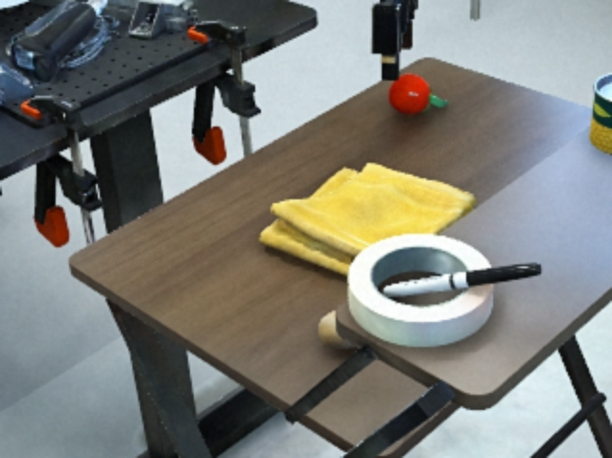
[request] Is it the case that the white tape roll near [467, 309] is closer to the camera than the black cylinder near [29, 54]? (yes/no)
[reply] yes
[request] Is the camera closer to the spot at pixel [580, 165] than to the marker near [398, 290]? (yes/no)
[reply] no
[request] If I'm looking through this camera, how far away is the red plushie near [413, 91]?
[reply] 1.37 m
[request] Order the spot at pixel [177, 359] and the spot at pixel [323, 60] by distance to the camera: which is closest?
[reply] the spot at pixel [177, 359]
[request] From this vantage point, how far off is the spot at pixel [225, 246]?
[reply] 1.18 m
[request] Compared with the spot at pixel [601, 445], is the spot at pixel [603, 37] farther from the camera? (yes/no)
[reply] yes
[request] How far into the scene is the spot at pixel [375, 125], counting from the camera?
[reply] 1.38 m
